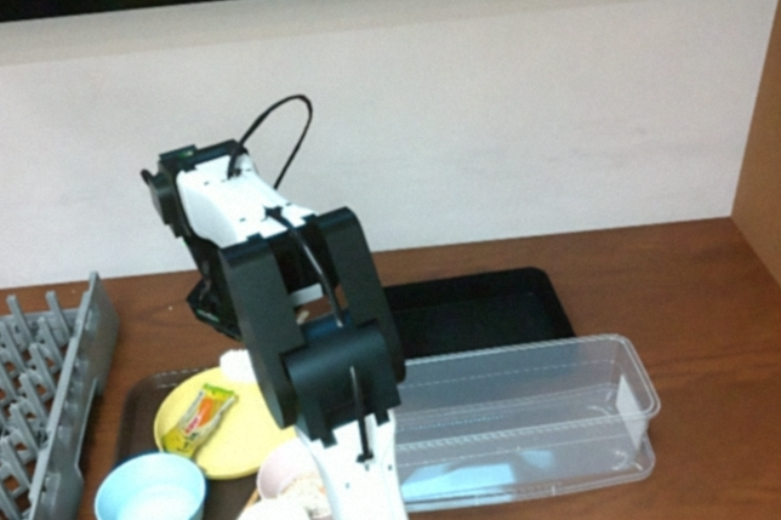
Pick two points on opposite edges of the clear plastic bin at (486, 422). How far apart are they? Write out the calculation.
Actual size ≈ 29.7 cm
Opposite edges: (403, 430), (657, 396)
Size in the image = √((657 - 403)² + (430 - 396)²) = 256 px
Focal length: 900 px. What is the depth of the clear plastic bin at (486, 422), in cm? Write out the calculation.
Distance = focal length · actual size / size in the image = 900 · 29.7 / 256 = 104.4 cm
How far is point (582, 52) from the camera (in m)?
1.18
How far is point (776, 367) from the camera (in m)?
1.12
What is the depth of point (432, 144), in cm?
126.1
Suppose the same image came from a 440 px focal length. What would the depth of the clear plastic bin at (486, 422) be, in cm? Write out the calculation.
Distance = focal length · actual size / size in the image = 440 · 29.7 / 256 = 51.0 cm
